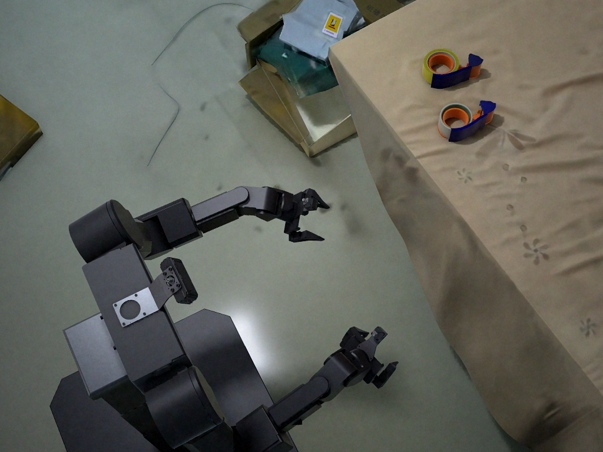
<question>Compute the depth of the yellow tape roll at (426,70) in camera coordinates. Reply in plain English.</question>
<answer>I'd estimate 2.21 meters.</answer>
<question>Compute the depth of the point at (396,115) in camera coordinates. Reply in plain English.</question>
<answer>I'd estimate 2.21 meters.</answer>
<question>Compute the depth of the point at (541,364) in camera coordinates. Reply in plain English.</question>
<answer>I'd estimate 2.10 meters.</answer>
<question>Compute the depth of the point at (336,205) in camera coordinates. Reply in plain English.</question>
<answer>I'd estimate 2.94 meters.</answer>
